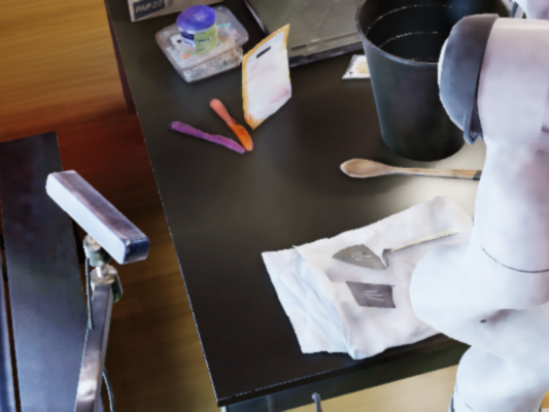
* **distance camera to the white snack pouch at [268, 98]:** 1.9 m.
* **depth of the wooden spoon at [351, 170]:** 1.8 m.
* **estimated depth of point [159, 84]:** 2.1 m.
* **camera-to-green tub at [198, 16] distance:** 2.0 m.
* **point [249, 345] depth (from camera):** 1.6 m.
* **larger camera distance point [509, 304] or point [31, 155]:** Point [31, 155].
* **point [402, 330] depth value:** 1.6 m.
